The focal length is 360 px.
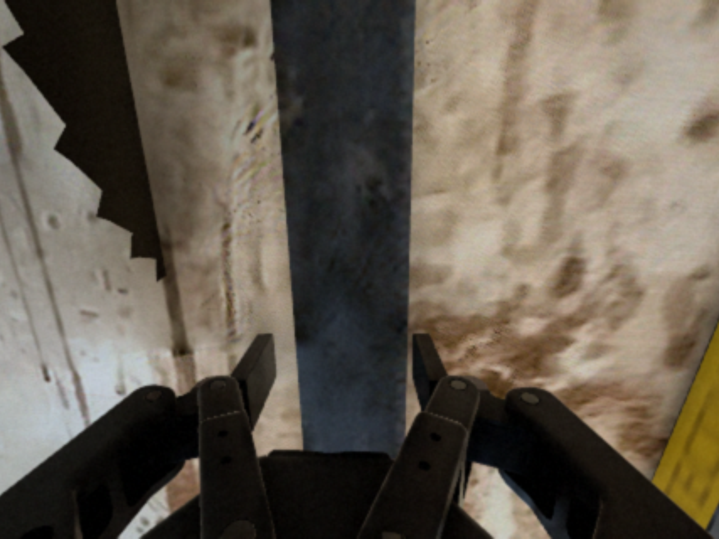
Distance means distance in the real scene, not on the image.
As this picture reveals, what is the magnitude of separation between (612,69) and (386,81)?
8.2cm

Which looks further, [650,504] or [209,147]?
[209,147]

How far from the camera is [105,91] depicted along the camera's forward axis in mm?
117

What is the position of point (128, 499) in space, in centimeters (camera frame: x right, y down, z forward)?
(-6.4, 6.4, 9.5)

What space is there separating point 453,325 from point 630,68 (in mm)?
117

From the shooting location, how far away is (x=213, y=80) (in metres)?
0.136

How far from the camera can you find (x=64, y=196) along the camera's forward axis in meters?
0.148

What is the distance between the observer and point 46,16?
0.296ft

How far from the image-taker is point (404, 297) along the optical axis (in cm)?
15.9

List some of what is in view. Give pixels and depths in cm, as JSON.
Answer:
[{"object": "circular saw blade", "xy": [83, 78], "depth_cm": 10.5}]

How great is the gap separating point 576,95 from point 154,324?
0.203 metres

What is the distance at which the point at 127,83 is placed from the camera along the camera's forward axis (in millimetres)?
133

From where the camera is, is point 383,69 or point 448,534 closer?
point 448,534

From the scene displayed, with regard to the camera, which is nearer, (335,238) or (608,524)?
(608,524)

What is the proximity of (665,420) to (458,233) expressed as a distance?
136 millimetres

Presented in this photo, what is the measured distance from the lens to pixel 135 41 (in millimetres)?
132

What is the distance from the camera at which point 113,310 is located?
0.163 meters

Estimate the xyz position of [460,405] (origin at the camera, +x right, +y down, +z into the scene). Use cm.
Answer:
(2.7, 3.7, 9.9)
